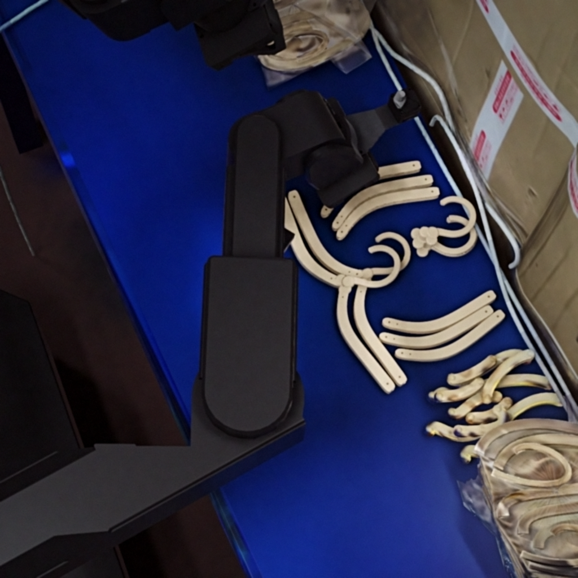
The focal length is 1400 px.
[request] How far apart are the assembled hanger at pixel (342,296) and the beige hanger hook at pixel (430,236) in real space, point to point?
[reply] 0.4 ft
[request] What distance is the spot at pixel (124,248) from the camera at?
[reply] 5.0 ft
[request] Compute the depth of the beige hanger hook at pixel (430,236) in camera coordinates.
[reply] 5.0 ft
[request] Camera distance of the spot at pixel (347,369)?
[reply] 4.9 ft
